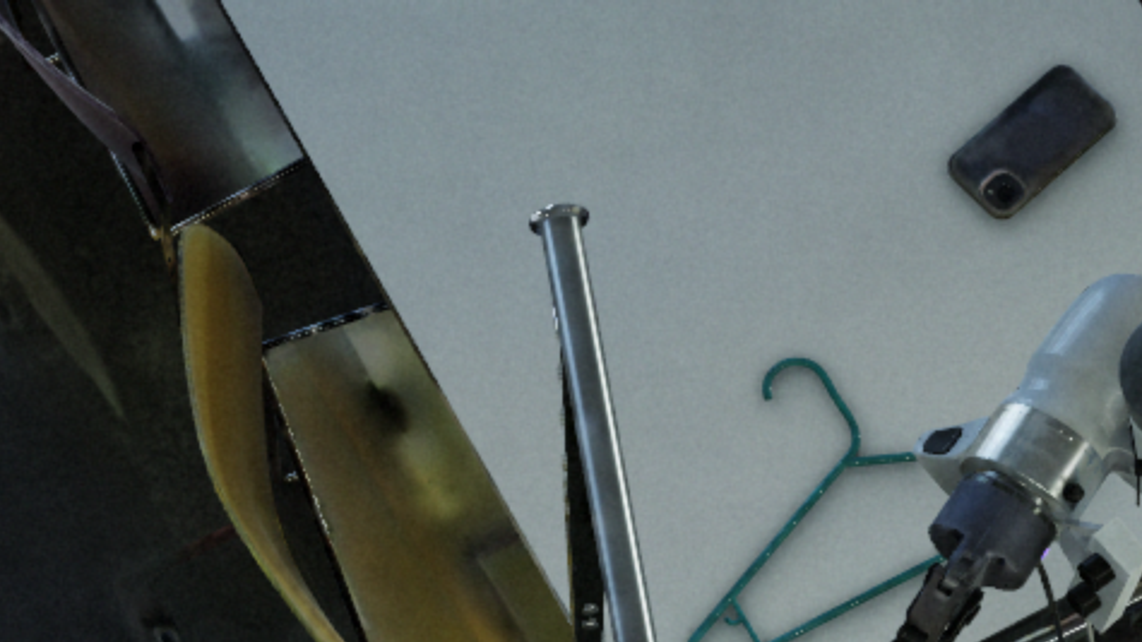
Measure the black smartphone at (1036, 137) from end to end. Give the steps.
Actual size ≈ 15.8 cm
Edge pixels: (969, 196), (1093, 88)
Apparent size = √((1093 − 969)² + (196 − 88)²) = 164 px
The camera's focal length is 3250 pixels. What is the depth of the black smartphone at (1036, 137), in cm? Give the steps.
Depth = focal length × actual size ÷ apparent size = 3250 × 15.8 ÷ 164 = 313.1 cm
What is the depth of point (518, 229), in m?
2.948
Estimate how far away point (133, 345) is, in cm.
371.0
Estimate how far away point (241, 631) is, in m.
3.614
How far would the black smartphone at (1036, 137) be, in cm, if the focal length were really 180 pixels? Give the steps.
Depth = focal length × actual size ÷ apparent size = 180 × 15.8 ÷ 164 = 17.3 cm
